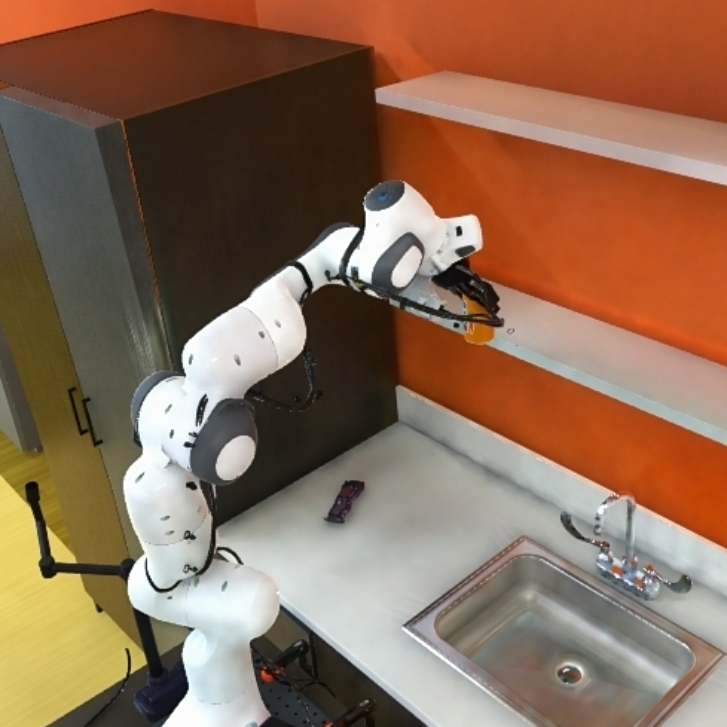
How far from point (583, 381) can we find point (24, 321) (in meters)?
1.510

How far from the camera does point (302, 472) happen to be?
239.4 cm

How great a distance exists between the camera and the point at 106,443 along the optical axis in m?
2.472

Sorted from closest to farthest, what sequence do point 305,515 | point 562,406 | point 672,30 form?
point 672,30 → point 562,406 → point 305,515

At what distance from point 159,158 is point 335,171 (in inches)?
17.25

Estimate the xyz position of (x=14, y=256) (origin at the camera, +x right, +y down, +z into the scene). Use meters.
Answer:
(-0.851, -0.260, 2.391)

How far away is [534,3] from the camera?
1729 mm

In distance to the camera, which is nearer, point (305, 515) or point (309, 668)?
point (309, 668)

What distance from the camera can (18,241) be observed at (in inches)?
91.20

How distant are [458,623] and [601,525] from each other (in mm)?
369

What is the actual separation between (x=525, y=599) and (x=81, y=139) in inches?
51.24

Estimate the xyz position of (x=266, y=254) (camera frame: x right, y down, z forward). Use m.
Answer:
(-0.205, -0.230, 2.089)

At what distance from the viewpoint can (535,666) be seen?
1992 millimetres

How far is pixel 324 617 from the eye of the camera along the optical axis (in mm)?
2000

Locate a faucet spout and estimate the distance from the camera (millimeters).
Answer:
(631, 506), 1913 millimeters

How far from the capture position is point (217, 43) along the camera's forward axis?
2248 mm

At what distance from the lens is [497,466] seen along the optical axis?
7.653 feet
